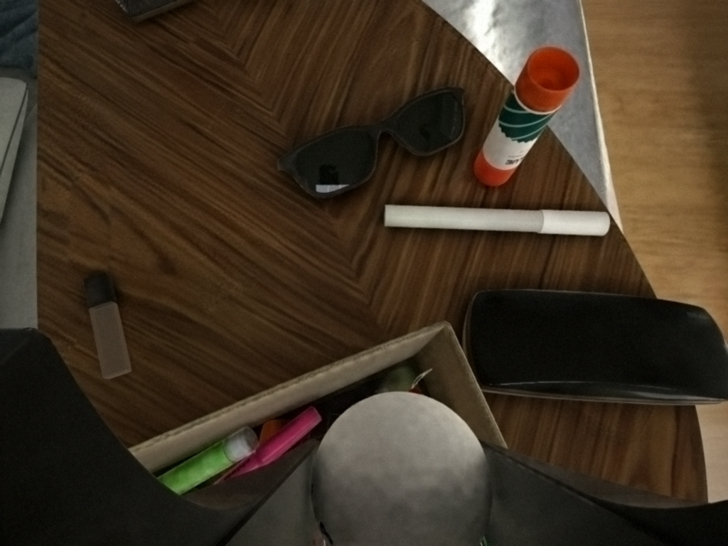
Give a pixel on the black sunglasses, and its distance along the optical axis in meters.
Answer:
[436,126], 0.317 meters

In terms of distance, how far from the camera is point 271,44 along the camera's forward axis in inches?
13.76

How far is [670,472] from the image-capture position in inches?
10.92

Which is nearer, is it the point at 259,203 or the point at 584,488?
the point at 584,488

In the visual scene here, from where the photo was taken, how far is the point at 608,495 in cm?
6.7

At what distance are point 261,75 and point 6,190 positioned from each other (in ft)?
1.851

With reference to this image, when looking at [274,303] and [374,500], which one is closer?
[374,500]

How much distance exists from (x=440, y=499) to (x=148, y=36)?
0.383 m

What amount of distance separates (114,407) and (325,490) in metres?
0.232

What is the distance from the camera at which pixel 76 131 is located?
32.7 cm

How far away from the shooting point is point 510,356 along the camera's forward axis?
0.264m

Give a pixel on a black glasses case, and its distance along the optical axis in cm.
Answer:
(532, 350), 26.4 cm

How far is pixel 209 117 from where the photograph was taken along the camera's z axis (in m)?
0.332

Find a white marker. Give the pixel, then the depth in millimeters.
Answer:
[456,217], 302 millimeters

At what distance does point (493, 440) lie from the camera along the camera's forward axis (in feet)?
0.603

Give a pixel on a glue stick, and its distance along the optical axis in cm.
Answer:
(505, 147), 27.6 cm

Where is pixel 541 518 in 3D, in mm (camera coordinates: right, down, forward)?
(31, 43, 81)

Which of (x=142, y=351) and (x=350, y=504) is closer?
(x=350, y=504)

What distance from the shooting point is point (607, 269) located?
12.18 inches

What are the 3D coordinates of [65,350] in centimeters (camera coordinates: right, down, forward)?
(-18.5, 4.8, 28.7)

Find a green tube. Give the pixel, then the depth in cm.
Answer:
[203,465], 22.9 cm

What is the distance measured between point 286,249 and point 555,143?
206 mm
